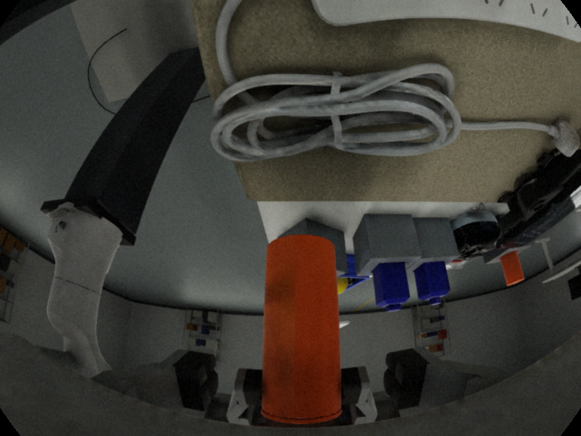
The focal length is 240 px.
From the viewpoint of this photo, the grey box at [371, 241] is 354 mm away.
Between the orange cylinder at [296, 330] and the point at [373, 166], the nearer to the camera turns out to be the orange cylinder at [296, 330].
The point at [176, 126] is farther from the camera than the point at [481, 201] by 369 mm.
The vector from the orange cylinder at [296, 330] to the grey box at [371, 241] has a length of 272 mm.
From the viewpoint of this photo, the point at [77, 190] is 366 mm away.
